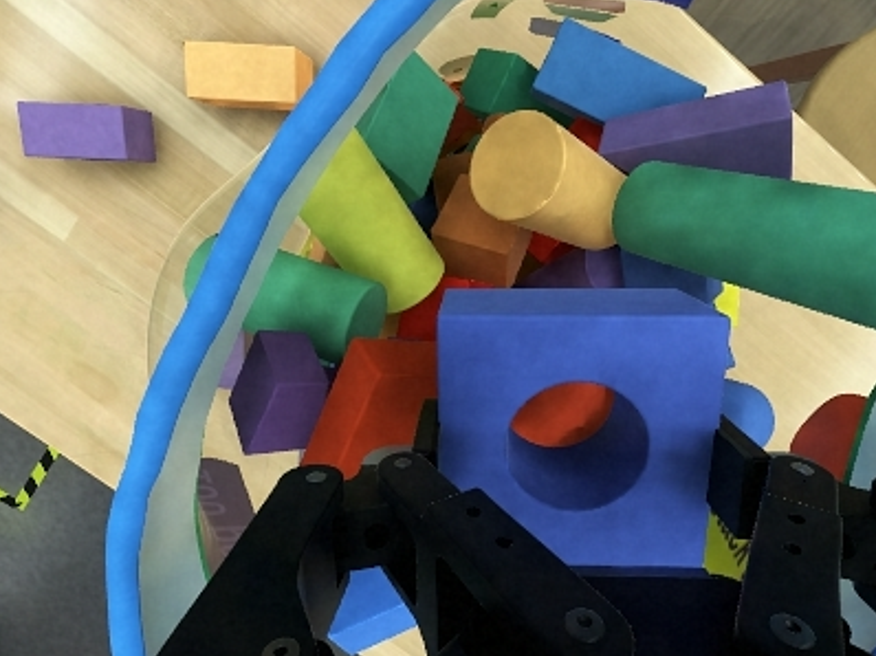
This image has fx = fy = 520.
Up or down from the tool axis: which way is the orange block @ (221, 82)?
The gripper should go up.
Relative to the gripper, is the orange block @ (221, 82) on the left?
yep
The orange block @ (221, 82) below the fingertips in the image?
Nope.
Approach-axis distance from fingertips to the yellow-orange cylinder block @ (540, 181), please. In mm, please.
Estimated 23 millimetres.
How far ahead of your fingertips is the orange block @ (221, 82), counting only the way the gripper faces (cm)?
Still 20.5 centimetres.
